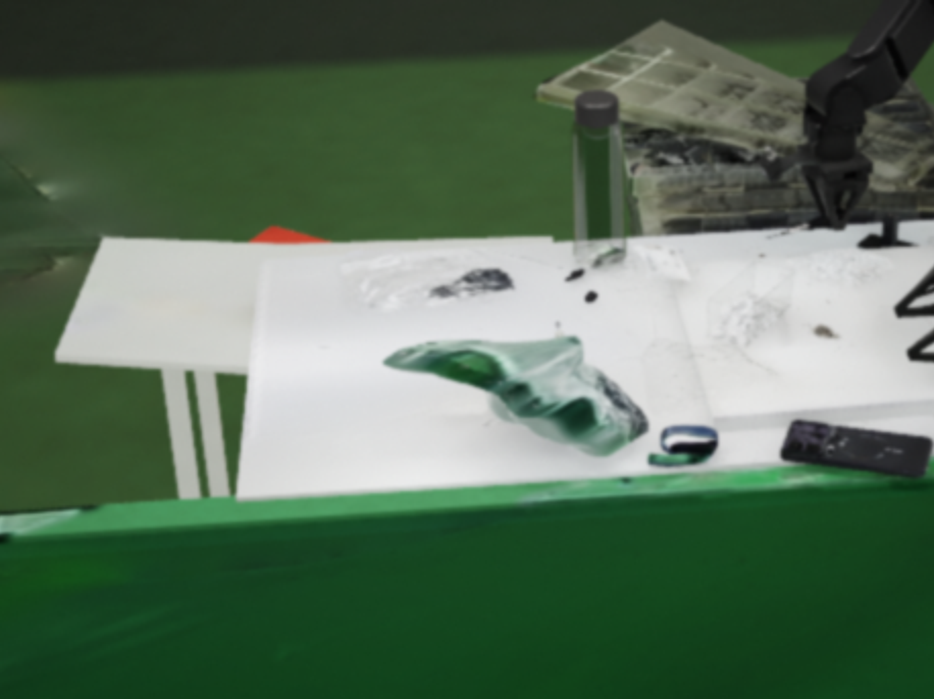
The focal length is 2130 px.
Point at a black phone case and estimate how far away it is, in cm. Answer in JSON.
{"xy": [820, 447], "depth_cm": 240.6}
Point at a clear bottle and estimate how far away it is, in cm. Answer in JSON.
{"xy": [606, 157], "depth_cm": 275.3}
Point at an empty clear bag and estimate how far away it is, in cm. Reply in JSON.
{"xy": [682, 386], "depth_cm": 249.5}
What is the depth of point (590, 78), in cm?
316.3
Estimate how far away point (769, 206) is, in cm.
293.6
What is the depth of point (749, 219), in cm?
294.7
